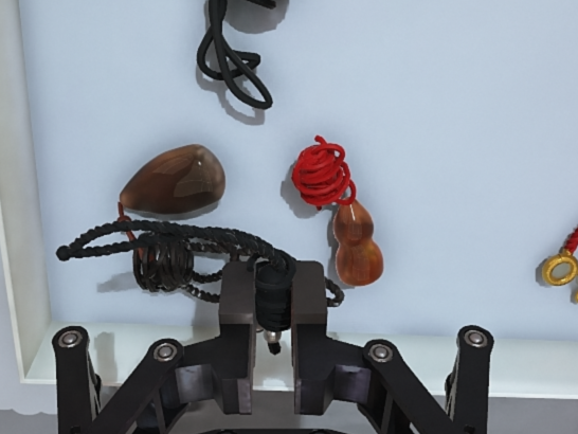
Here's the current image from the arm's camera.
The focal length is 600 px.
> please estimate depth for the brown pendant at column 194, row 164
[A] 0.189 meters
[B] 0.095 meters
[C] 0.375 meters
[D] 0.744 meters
A
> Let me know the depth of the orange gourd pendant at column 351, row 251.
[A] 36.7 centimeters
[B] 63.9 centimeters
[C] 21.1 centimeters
C
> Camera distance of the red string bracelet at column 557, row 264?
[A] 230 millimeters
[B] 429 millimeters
A
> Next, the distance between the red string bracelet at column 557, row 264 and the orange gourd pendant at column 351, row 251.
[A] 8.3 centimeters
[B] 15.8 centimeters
A
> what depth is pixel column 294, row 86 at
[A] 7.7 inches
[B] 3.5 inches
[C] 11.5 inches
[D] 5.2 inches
A
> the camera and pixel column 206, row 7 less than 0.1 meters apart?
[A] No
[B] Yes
A
